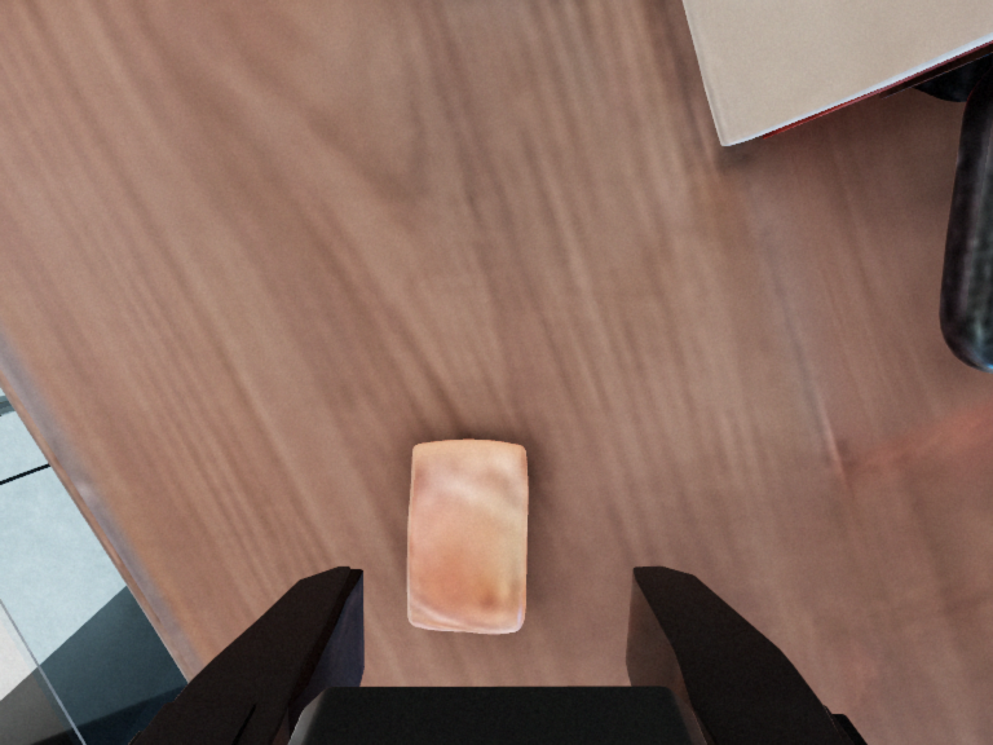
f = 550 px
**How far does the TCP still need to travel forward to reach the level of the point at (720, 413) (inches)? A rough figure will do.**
Still 2 inches.

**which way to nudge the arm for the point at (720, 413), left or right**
right

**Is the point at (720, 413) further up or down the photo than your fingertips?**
In the photo, the point at (720, 413) appears further up.

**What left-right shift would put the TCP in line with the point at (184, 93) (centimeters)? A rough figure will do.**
For the point at (184, 93): 7 centimeters to the left.

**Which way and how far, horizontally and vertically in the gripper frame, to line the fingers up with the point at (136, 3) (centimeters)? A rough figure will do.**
To center the point at (136, 3) on the tool axis, the gripper moves 8 centimeters to the left and 12 centimeters up.

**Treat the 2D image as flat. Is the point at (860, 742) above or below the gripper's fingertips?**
In the 2D image, the point at (860, 742) is below the gripper's fingertips.

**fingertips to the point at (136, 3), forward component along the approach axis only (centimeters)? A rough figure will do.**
Roughly 4 centimeters ahead of the tips.

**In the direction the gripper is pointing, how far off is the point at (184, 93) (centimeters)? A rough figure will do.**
4 centimeters more.

